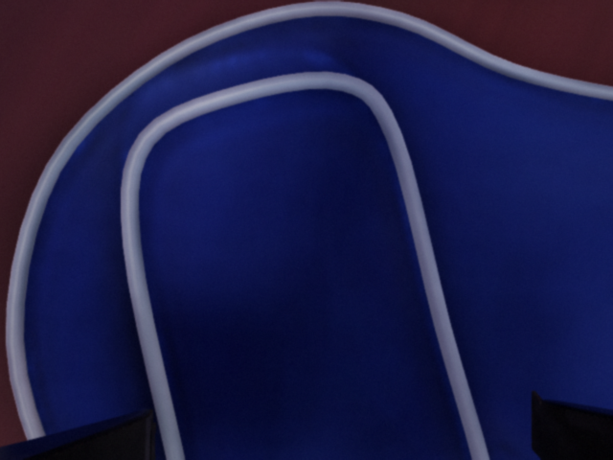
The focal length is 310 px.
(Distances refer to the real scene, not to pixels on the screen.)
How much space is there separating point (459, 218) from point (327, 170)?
49 mm

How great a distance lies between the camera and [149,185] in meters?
0.08

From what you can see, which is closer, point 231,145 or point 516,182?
point 231,145

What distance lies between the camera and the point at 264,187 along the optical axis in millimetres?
78

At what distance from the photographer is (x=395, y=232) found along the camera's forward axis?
0.08 metres

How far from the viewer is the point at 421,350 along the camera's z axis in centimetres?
8.2

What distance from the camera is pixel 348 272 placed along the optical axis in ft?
0.26

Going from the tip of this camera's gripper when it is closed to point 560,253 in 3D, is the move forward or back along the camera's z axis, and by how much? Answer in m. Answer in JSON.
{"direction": "forward", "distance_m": 0.030}

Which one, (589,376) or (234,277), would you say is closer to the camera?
(234,277)

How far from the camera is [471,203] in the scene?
3.98 inches

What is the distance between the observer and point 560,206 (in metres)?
0.10

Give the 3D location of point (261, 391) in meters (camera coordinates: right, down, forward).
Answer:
(-0.011, 0.040, 0.077)

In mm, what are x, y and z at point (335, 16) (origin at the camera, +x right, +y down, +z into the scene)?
(9, -69, 101)

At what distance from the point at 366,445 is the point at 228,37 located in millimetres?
123

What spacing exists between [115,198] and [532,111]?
0.14m

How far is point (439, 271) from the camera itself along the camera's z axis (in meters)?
0.10

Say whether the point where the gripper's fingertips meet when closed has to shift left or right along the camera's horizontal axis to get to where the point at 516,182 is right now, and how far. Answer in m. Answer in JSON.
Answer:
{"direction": "right", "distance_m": 0.058}

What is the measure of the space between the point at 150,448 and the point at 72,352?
40 mm

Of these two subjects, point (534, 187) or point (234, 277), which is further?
point (534, 187)

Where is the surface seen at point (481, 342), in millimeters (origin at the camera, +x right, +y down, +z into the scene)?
(54, 35, 99)

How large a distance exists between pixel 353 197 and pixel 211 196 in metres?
0.04

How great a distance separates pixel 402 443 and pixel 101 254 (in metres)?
0.10

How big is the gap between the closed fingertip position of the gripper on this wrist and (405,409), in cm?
1.7

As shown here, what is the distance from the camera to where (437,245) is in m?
0.10

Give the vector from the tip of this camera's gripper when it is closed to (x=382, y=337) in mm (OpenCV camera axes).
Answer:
(10, -19, 8)
